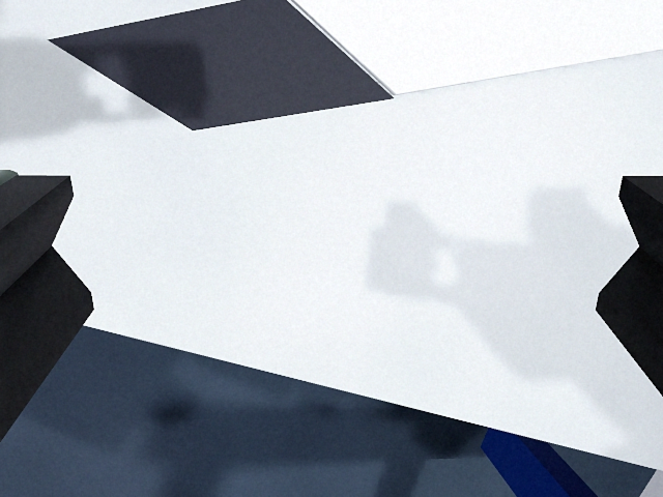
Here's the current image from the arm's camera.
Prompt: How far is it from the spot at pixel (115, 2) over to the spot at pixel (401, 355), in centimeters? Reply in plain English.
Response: The 3D distance between the spot at pixel (115, 2) and the spot at pixel (401, 355) comes to 22.8 cm.

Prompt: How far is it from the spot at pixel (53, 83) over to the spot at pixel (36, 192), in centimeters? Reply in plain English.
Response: The 3D distance between the spot at pixel (53, 83) and the spot at pixel (36, 192) comes to 23.2 cm.

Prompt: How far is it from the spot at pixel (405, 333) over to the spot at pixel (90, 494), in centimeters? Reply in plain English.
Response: The 3D distance between the spot at pixel (405, 333) and the spot at pixel (90, 494) comes to 104.5 cm.

